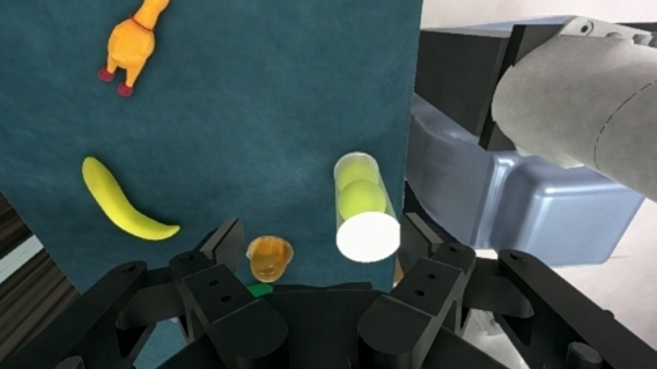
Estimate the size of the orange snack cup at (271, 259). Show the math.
Real size ≈ 8.7 cm
Edge pixels: (248, 245), (285, 268)
Size in pixels = √((285 − 248)² + (268 − 245)²) = 44 px
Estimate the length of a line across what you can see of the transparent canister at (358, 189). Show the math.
Real size ≈ 6.4 cm
Edge pixels: (335, 194), (383, 185)
Size in pixels = √((383 − 335)² + (194 − 185)²) = 49 px
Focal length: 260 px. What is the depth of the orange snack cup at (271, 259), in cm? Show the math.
Depth = focal length × real size ÷ size in pixels = 260 × 8.7 ÷ 44 = 51.4 cm
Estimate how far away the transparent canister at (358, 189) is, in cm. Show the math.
Depth = focal length × real size ÷ size in pixels = 260 × 6.4 ÷ 49 = 34.0 cm
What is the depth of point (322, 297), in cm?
7.6
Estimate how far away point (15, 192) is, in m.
0.459
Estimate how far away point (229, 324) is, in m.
0.057
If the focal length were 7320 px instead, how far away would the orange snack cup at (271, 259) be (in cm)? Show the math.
Depth = focal length × real size ÷ size in pixels = 7320 × 8.7 ÷ 44 = 1447.4 cm
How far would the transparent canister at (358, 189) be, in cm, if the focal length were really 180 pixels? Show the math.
Depth = focal length × real size ÷ size in pixels = 180 × 6.4 ÷ 49 = 23.5 cm
